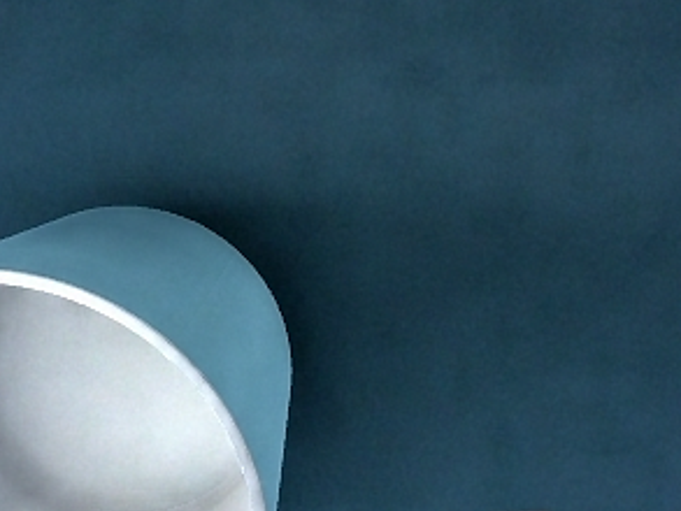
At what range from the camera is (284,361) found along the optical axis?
265 millimetres

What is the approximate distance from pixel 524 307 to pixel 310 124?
60 mm

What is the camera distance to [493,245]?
0.283m

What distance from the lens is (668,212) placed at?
280 mm

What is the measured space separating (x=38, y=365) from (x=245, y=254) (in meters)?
0.050

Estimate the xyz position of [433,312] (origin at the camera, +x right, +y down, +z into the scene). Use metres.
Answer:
(0.020, 0.012, 0.286)

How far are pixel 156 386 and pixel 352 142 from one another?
0.067m

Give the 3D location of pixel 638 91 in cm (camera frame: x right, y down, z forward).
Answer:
(6.2, -3.4, 27.6)

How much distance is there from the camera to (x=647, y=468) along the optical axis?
290 millimetres

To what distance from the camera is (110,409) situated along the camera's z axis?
287 mm

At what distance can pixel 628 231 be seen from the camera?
0.923 feet

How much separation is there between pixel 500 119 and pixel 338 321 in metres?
0.055

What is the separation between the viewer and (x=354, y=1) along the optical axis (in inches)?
10.84

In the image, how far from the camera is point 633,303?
28.4cm

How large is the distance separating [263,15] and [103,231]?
0.066 metres

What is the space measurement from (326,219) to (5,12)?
79mm

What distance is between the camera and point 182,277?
0.224m

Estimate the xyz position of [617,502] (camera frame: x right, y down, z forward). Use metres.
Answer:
(0.061, 0.055, 0.292)
